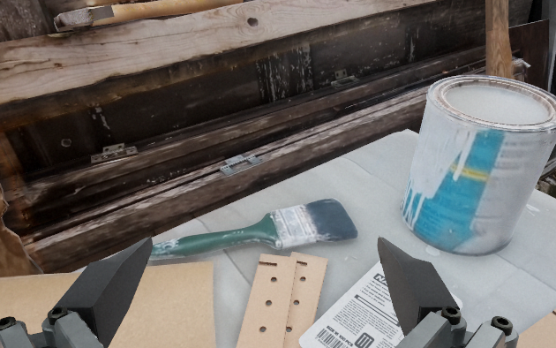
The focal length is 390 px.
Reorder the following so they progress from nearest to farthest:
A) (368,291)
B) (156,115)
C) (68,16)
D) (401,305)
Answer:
(401,305) < (368,291) < (68,16) < (156,115)

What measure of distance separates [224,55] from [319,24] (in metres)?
0.209

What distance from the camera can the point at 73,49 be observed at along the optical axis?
598 millimetres

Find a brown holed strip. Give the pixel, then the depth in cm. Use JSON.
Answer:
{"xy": [264, 317], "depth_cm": 30.3}

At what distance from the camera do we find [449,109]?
0.314 metres

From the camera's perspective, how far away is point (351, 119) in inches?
36.09

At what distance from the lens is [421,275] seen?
0.457ft

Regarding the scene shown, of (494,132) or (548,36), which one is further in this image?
(548,36)

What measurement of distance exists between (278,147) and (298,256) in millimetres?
477

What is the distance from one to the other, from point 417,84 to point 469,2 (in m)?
0.312

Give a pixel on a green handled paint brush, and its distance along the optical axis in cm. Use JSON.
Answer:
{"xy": [281, 232], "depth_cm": 37.0}

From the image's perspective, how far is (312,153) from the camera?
2.725 ft

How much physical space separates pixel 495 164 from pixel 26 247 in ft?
2.052

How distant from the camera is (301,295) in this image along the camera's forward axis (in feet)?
1.060

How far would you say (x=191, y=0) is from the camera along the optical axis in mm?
692

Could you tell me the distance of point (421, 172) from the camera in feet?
1.175

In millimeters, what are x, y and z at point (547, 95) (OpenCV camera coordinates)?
(229, -66, 333)

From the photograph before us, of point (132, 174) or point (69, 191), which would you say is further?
point (132, 174)

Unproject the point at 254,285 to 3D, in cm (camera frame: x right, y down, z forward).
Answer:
(-1.9, 9.3, 32.8)
